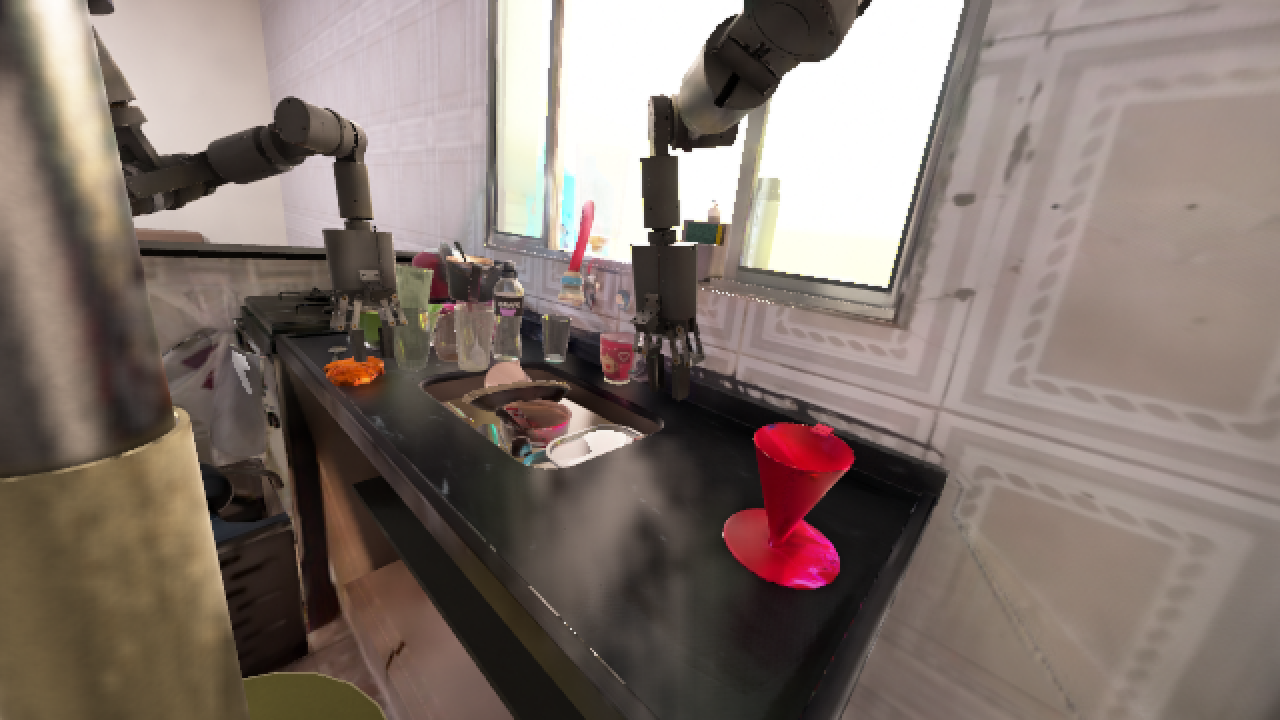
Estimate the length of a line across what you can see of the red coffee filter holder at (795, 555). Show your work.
Actual size ≈ 17.6 cm
Opposite edges: (777, 583), (798, 424)
Size in the image = √((798 - 777)² + (583 - 424)²) = 160 px
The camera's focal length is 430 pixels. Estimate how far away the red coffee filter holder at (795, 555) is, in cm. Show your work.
Distance = focal length · actual size / size in the image = 430 · 17.6 / 160 = 47.3 cm
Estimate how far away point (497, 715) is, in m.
0.984
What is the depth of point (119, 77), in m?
0.593
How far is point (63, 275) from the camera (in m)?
0.329
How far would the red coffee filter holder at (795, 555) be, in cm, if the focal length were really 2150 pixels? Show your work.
Distance = focal length · actual size / size in the image = 2150 · 17.6 / 160 = 236.5 cm
